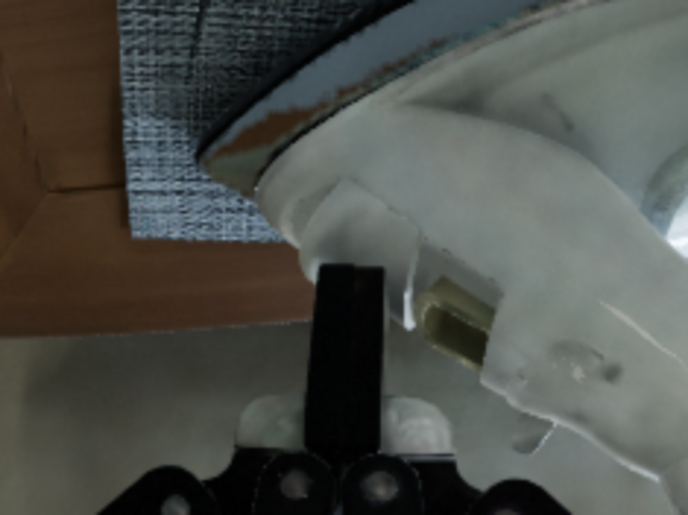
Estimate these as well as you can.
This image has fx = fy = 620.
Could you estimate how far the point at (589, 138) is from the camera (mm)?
123mm from the camera.
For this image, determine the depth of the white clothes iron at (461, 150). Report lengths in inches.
It's roughly 4.8in from the lens.
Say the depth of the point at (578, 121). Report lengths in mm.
Estimated at 122mm.
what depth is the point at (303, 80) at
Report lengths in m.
About 0.140m from the camera.
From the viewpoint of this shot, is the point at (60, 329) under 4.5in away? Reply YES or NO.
NO
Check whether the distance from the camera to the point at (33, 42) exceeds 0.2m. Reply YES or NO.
NO
